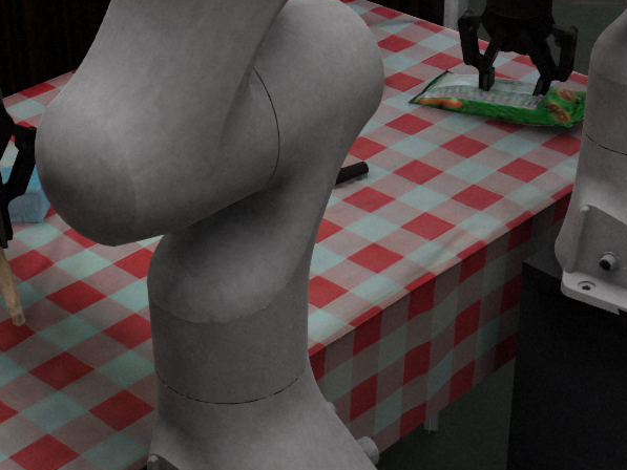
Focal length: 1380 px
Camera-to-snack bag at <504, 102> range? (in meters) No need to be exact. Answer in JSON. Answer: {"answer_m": 1.6}
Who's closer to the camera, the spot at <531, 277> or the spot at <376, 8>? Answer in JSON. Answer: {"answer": "spot at <531, 277>"}
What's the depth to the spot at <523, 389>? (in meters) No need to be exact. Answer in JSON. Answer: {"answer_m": 1.4}
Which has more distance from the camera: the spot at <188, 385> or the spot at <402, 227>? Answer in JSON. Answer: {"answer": "spot at <402, 227>"}
